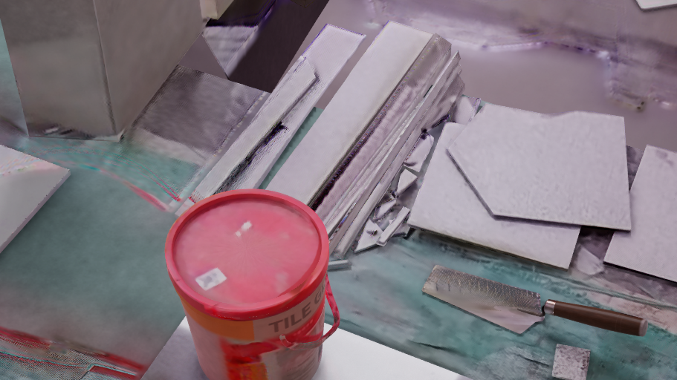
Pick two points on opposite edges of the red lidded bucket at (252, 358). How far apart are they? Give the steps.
Actual size ≈ 21.7 cm
Edges: (193, 340), (336, 330)
Size in the image = √((336 - 193)² + (340 - 330)²) = 143 px
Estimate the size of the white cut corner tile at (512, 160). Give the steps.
Actual size ≈ 31.3 cm
Edges: (450, 153), (627, 173)
Size in the image = √((627 - 450)² + (173 - 153)²) = 178 px
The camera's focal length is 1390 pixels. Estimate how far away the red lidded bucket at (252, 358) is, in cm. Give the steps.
Distance = focal length × actual size / size in the image = 1390 × 21.7 / 143 = 210.9 cm
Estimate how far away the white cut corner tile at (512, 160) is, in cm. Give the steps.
Distance = focal length × actual size / size in the image = 1390 × 31.3 / 178 = 244.4 cm
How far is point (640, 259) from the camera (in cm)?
231.2
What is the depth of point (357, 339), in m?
2.21
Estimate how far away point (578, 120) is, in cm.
251.7
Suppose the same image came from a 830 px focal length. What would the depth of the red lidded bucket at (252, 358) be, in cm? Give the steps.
Distance = focal length × actual size / size in the image = 830 × 21.7 / 143 = 126.0 cm
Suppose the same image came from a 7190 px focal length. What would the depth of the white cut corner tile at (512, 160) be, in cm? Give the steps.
Distance = focal length × actual size / size in the image = 7190 × 31.3 / 178 = 1264.3 cm
